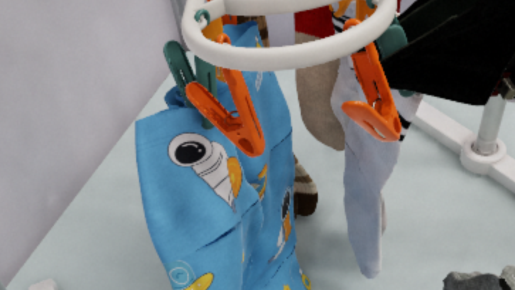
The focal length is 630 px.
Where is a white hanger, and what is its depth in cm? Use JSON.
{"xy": [197, 30], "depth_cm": 37.2}
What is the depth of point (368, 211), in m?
0.590
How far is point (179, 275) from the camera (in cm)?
46.5
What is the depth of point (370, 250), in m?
0.618
